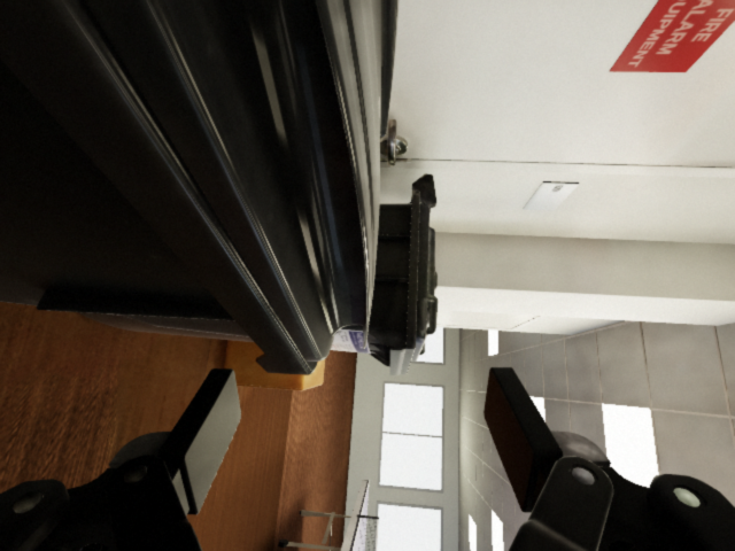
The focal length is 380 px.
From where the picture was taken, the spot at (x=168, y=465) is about 9.1 centimeters away.
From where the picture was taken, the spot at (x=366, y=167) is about 17.8 centimeters away.
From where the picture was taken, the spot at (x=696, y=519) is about 7.2 centimeters away.
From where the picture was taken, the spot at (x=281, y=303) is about 22.5 centimeters away.
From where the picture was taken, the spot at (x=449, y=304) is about 199.4 centimeters away.
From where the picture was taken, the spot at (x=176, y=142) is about 11.8 centimeters away.
